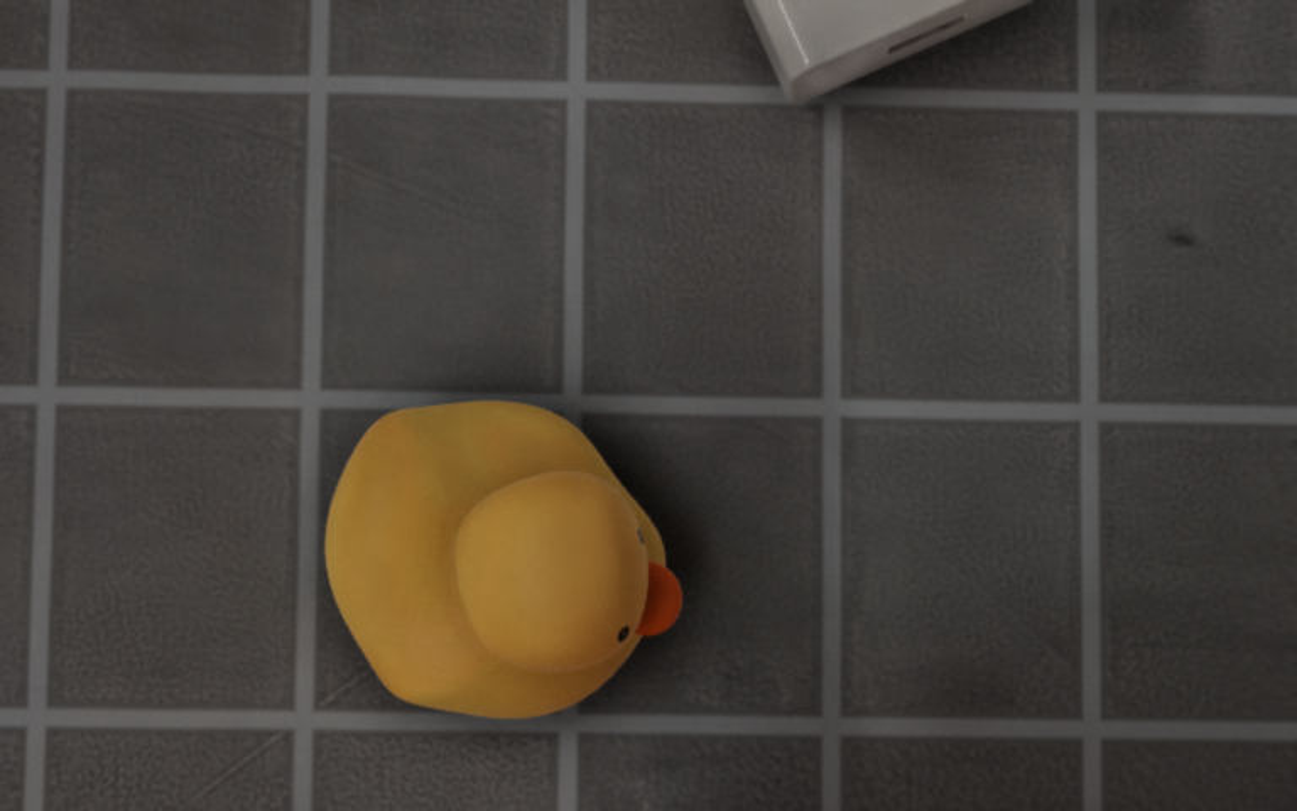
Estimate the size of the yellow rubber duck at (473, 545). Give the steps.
Actual size ≈ 5.0 cm
Edges: (377, 420), (589, 695)
Size in the image = √((589 - 377)² + (695 - 420)²) = 347 px
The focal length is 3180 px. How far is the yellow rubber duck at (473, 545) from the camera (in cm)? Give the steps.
Depth = focal length × actual size / size in the image = 3180 × 5.0 / 347 = 45.8 cm
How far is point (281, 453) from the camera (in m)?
0.472
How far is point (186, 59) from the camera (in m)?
0.478
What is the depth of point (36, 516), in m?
0.469
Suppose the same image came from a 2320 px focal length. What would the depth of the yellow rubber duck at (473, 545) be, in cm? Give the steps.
Depth = focal length × actual size / size in the image = 2320 × 5.0 / 347 = 33.4 cm
